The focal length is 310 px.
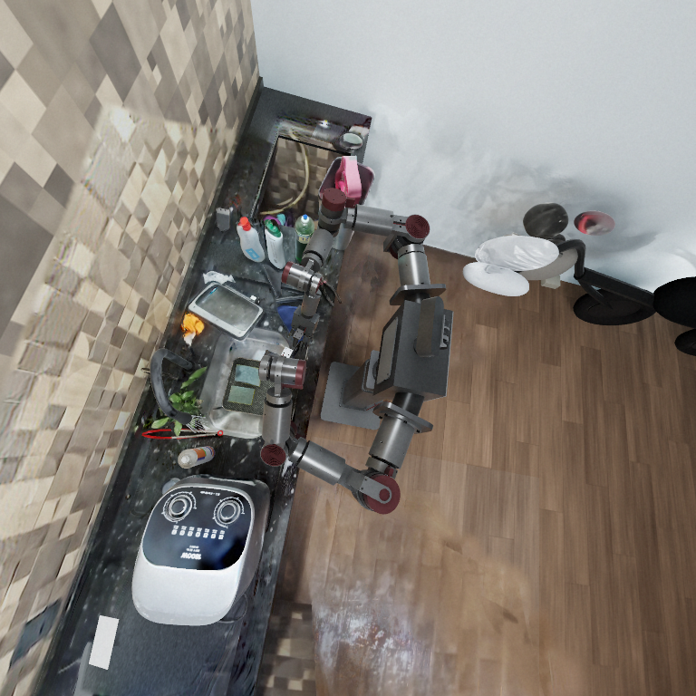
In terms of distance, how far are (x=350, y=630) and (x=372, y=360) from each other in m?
1.741

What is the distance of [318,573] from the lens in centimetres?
191.2

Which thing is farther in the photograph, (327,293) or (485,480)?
(485,480)

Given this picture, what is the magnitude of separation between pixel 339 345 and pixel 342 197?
1438mm

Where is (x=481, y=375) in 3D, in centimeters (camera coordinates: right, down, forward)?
(105.0, 21.7, 240.9)

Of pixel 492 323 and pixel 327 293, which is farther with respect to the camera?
pixel 492 323

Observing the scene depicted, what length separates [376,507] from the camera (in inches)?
30.93

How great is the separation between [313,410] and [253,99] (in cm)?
181.7

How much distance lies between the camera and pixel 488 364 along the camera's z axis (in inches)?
96.10

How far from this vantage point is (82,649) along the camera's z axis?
96.3 cm

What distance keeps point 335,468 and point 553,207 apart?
165.0cm

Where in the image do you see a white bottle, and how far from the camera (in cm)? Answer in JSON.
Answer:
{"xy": [277, 255], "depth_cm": 127.5}

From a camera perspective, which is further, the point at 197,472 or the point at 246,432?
the point at 246,432

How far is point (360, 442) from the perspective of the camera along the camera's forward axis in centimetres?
214.8

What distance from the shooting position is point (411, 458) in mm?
2171

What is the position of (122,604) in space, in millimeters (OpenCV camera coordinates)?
(-738, 842, 1005)

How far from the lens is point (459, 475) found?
7.176 feet

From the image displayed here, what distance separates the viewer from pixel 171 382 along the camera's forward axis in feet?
3.937

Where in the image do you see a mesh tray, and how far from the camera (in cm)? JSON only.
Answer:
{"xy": [255, 406], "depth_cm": 141.2}
